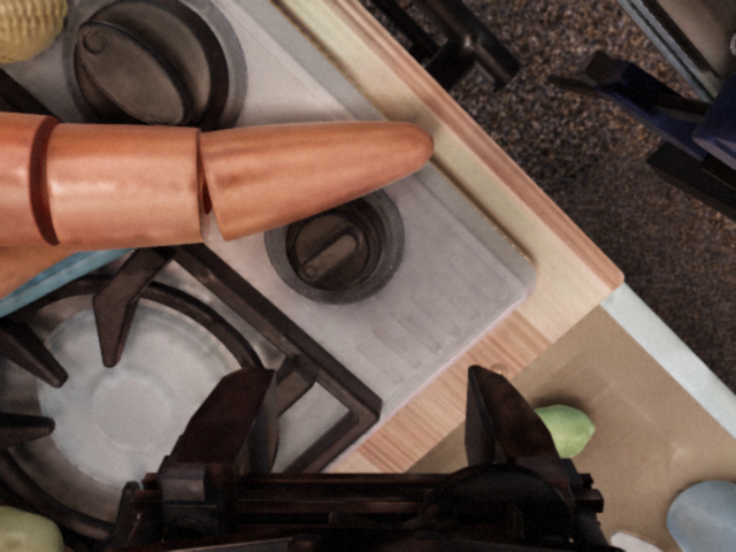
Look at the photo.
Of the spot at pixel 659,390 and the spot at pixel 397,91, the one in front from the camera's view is the spot at pixel 397,91.
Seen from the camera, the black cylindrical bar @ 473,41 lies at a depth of 251 millimeters.
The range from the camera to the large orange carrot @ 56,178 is 173 millimeters.
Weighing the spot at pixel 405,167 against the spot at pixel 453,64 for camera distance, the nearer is the spot at pixel 405,167.
